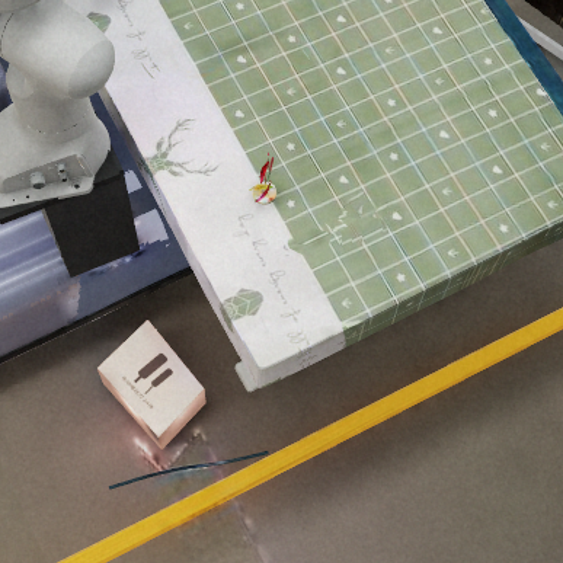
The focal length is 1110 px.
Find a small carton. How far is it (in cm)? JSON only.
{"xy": [160, 399], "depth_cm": 231.6}
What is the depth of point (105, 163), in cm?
180.1
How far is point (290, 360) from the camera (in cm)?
174.7
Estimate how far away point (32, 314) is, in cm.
215.4
